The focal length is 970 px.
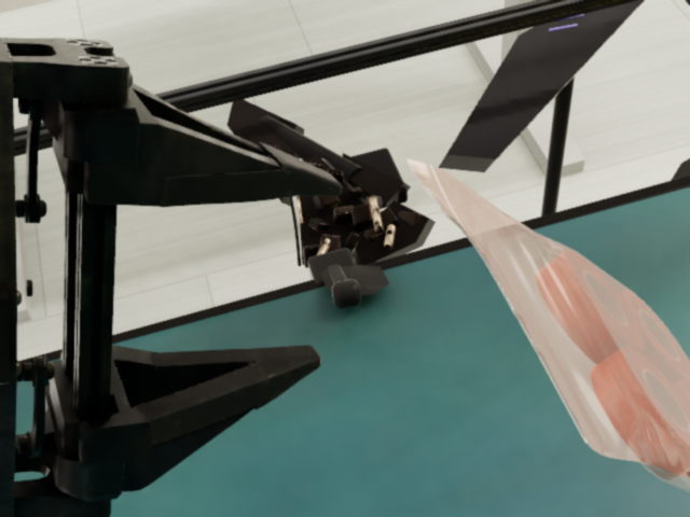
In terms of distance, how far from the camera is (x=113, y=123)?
26.8 centimetres

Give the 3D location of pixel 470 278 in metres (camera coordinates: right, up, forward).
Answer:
(0.111, -0.018, 0.857)

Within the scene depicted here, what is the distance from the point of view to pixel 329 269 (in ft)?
2.849

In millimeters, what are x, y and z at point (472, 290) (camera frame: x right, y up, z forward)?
(111, -28, 848)

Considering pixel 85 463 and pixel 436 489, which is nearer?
pixel 85 463

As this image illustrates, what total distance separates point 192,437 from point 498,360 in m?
0.509

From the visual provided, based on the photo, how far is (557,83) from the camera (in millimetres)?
1190

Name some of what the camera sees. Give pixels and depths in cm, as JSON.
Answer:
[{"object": "clear zip bag", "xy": [634, 417], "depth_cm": 38.3}]

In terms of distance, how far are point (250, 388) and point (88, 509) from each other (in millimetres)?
66

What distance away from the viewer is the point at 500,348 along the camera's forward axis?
0.807 metres

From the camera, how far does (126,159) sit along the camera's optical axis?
273mm

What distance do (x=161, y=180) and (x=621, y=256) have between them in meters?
0.651

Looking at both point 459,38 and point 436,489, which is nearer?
point 436,489

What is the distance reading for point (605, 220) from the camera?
2.912 feet

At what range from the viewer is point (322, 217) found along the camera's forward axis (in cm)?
95.7

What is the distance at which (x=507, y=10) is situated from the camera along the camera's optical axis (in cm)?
107.4

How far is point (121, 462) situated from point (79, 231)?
0.248ft

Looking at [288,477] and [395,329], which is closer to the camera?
[288,477]
